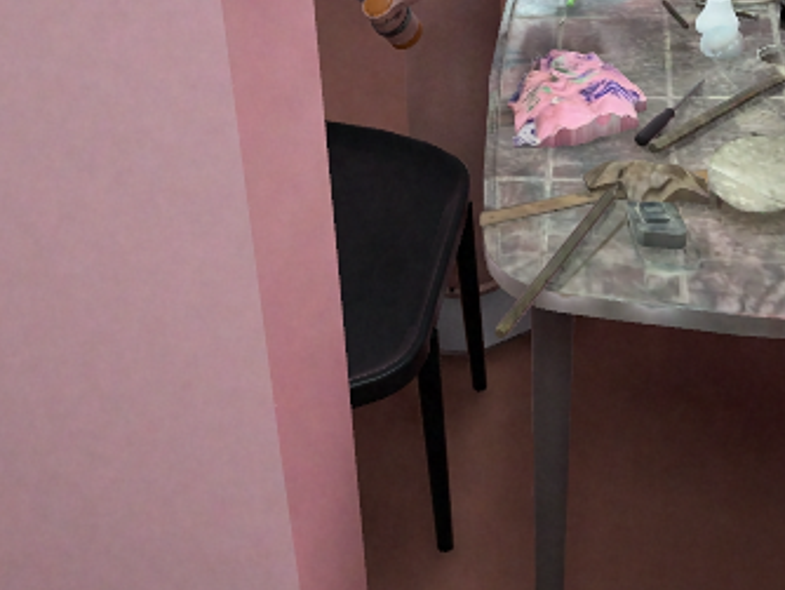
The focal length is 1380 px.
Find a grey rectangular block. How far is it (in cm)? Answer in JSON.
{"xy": [645, 226], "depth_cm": 150.1}
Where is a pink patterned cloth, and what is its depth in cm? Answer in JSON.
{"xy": [558, 88], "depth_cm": 176.9}
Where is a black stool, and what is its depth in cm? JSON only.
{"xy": [398, 245], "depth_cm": 216.1}
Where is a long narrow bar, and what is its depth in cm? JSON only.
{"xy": [689, 130], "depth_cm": 167.7}
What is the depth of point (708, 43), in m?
1.85
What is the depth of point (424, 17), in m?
2.37
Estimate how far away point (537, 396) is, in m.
1.74
